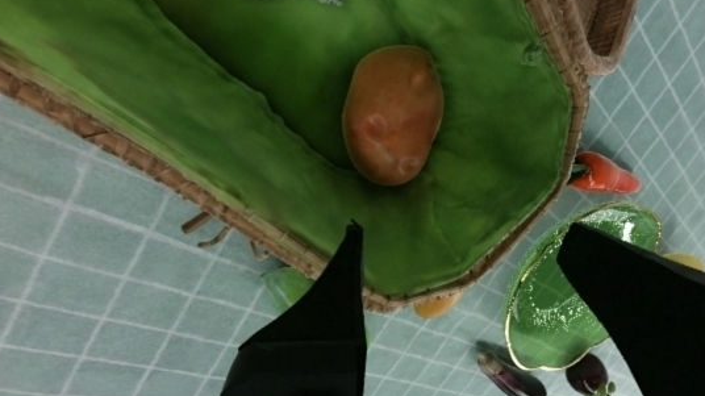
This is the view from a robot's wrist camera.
(1) The red carrot near (597, 170) or the purple eggplant near (516, 390): which one is farther away from the camera? Reply in plain English.
Solution: The purple eggplant lies farther out.
(2) I'm curious how wide the reddish-brown potato near (396, 117) is. Report lengths in metres. Reply in plain English.
Solution: Around 0.063m across.
(3) Tell me the distance from the viewpoint to the dark purple mangosteen near (583, 371). Report lengths in metres. Reply in plain English.
Solution: Its depth is about 0.455m.
(4) The dark purple mangosteen near (583, 371) to the reddish-brown potato near (396, 117), how far? Report lengths in metres. Reply in plain English.
Solution: Roughly 0.518m.
(5) Between the purple eggplant near (516, 390) and the red carrot near (597, 170), how far is it? Report lengths in metres. Reply in plain English.
Solution: Estimated: 0.302m.
